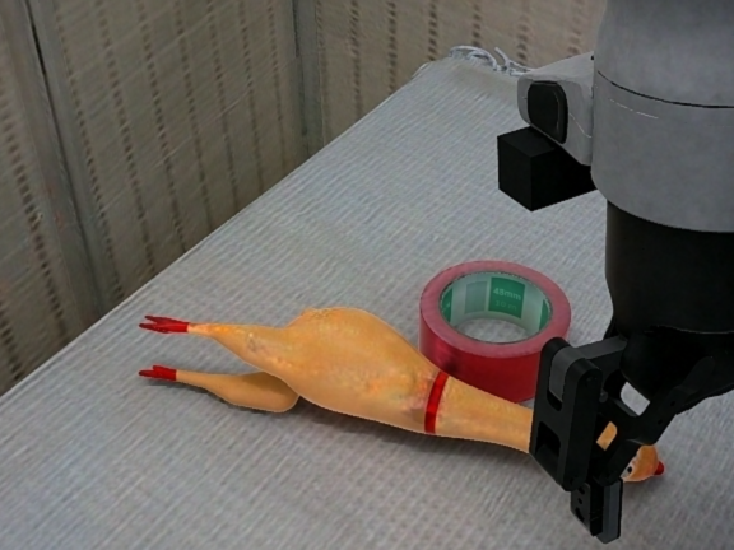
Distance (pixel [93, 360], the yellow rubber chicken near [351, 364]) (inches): 8.0
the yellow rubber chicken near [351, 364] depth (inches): 24.4
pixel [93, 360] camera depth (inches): 28.0
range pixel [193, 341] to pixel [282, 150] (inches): 26.7
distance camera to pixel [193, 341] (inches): 28.6
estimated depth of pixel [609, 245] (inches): 15.3
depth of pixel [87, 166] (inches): 37.8
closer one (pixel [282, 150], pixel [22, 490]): pixel [22, 490]
